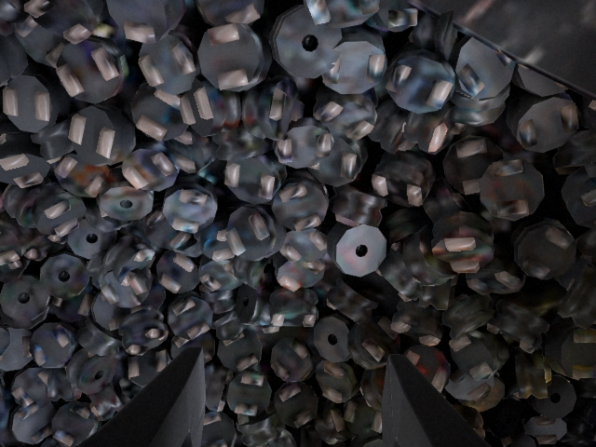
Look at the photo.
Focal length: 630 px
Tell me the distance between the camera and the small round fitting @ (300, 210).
Roughly 0.227 m.
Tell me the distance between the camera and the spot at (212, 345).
Roughly 0.291 m.
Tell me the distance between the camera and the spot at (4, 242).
Roughly 0.254 m.
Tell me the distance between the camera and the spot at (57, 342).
Roughly 0.282 m.
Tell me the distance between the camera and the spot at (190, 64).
Roughly 0.193 m.
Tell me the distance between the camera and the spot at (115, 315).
Roughly 0.286 m.
